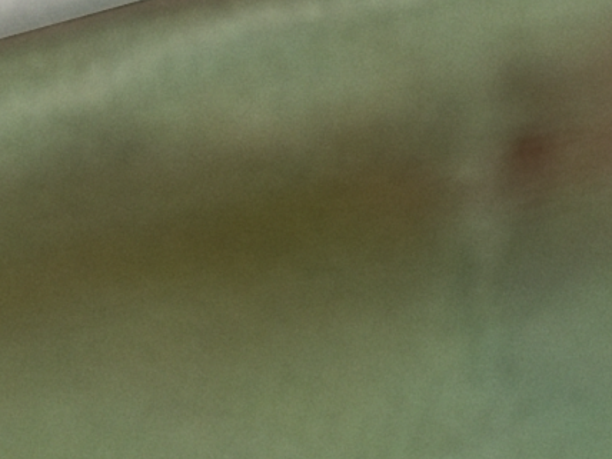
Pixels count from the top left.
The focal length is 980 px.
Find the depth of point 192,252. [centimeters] 26.6 cm or so.
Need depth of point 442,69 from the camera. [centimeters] Roughly 23.7 cm from the viewpoint.
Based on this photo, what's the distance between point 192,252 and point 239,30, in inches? roughly 2.6 in
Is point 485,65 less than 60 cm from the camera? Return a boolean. true
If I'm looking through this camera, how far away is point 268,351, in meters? Approximately 0.288 m.
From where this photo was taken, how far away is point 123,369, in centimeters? Approximately 28.7 cm.
